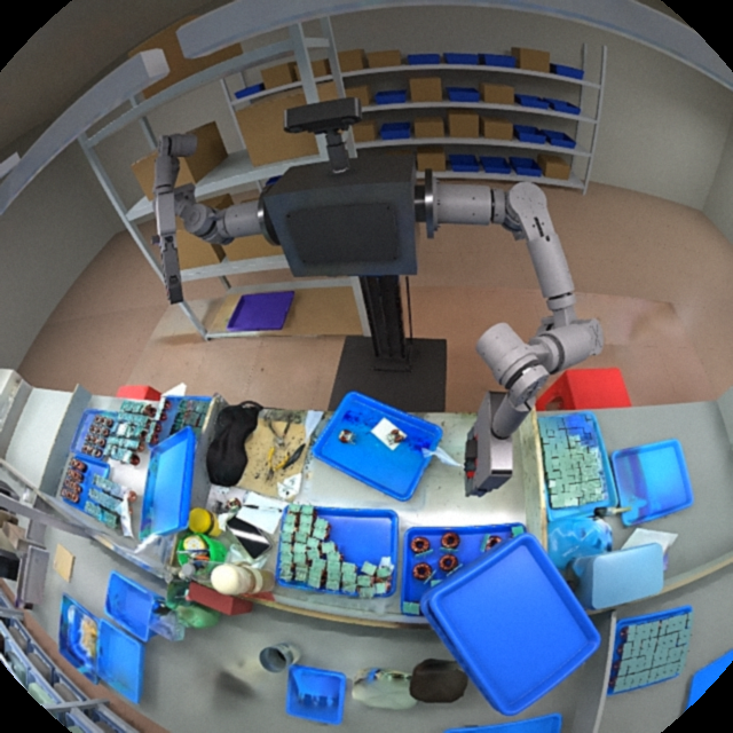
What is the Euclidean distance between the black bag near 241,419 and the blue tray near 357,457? 0.40 metres.
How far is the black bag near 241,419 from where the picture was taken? 0.99 metres.
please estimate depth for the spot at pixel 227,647 0.63 metres.
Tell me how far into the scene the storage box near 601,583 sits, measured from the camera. 0.45 metres.
